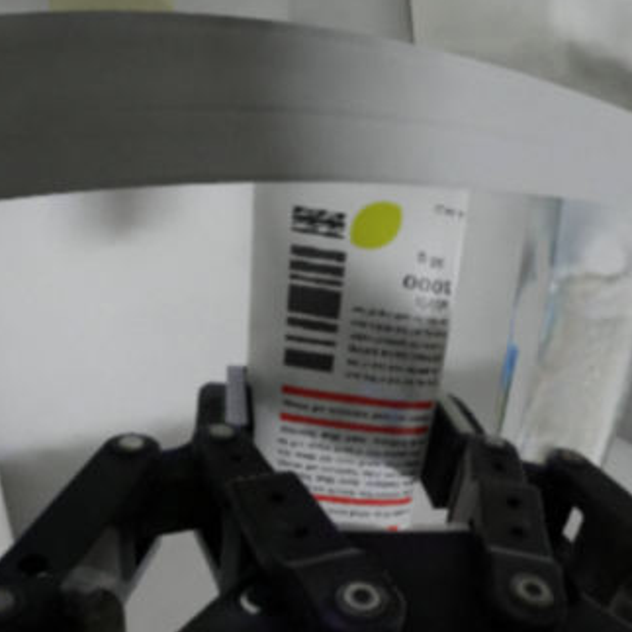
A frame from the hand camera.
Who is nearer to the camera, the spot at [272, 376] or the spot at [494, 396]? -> spot at [272, 376]
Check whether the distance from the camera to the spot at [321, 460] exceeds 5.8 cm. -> Yes
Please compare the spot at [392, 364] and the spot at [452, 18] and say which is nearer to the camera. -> spot at [392, 364]
